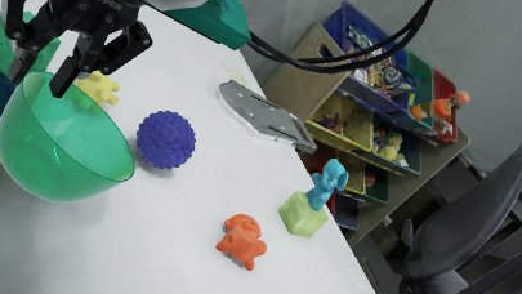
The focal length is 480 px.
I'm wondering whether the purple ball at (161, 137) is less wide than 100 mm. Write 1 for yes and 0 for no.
1
